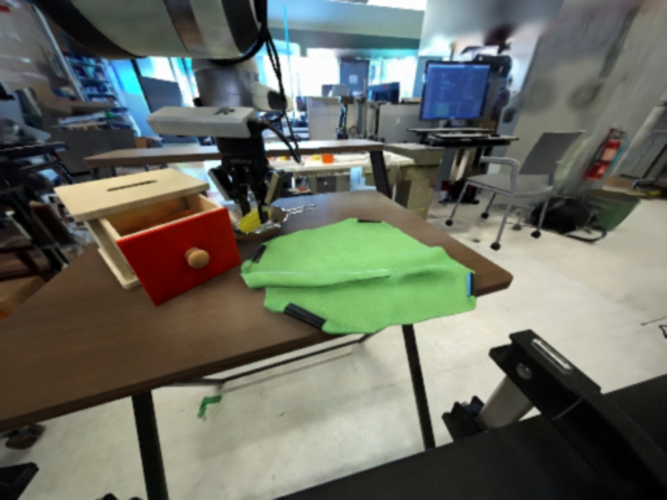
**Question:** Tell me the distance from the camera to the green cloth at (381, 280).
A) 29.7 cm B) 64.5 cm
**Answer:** A

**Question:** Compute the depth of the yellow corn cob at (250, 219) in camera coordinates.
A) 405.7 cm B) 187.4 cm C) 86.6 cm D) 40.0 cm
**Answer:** D

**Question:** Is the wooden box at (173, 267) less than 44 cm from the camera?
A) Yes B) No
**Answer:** A

